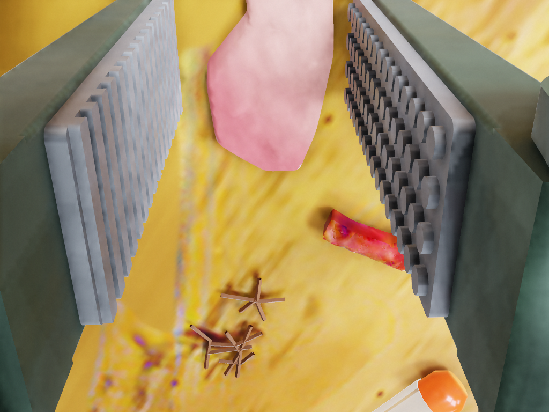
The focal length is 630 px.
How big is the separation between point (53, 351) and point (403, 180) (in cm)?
4.2

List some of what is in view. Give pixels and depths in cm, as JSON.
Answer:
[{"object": "small red bar", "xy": [373, 242], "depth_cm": 14.2}, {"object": "flat pink scrap", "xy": [291, 43], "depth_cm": 11.9}, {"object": "brown spiky debris", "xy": [239, 353], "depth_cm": 16.1}]

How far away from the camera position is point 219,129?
0.129 meters

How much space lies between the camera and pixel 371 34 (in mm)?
93

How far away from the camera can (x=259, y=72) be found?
4.83 inches

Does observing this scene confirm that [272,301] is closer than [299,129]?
No

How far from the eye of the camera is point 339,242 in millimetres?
140

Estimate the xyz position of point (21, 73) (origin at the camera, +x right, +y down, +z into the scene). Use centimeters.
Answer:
(-2.7, -1.4, 6.6)

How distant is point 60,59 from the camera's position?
0.070 metres

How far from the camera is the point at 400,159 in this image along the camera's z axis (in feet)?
0.249

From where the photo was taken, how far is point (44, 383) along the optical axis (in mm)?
53

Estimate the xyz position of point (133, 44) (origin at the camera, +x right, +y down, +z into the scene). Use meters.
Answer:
(-0.018, -0.021, 0.080)

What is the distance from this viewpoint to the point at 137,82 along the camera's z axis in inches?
3.12

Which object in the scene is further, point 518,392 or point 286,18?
point 286,18

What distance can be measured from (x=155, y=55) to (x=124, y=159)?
0.028 m

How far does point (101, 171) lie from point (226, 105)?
6.7 centimetres

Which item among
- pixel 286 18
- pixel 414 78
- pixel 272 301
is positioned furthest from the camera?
pixel 272 301

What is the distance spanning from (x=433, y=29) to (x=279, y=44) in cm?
4.4
